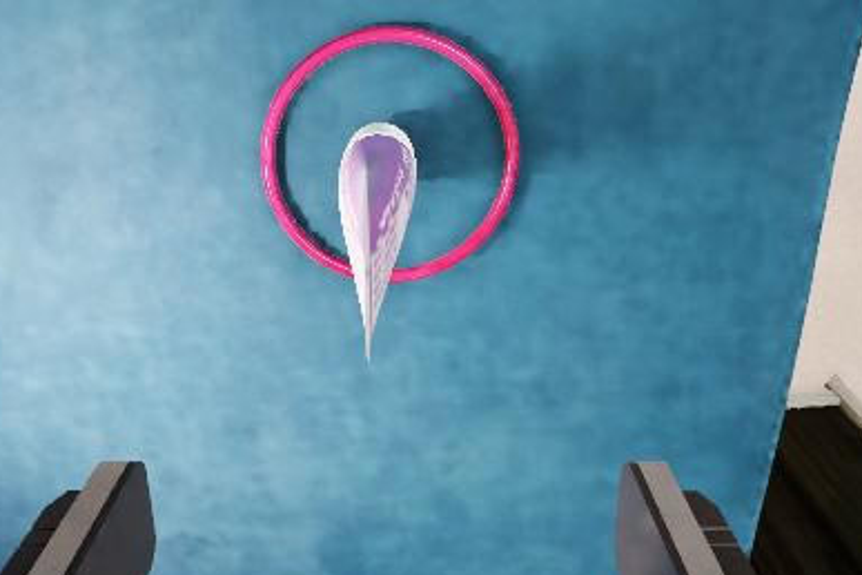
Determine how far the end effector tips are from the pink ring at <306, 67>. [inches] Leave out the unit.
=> 10.1
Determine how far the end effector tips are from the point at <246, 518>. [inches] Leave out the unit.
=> 13.1
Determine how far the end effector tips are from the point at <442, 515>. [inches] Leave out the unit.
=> 12.7
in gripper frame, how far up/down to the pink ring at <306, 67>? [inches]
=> 2.0 up
